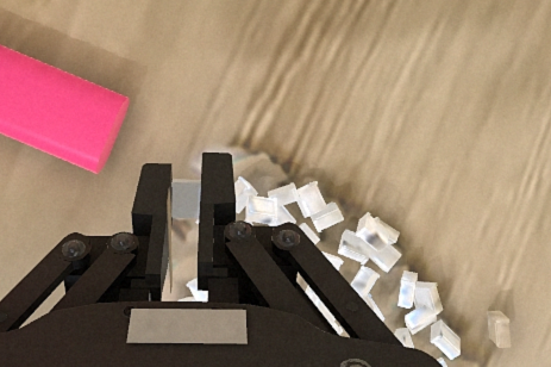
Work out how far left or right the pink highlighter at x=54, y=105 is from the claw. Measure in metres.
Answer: left by 0.043 m
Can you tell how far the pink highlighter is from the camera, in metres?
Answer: about 0.204 m
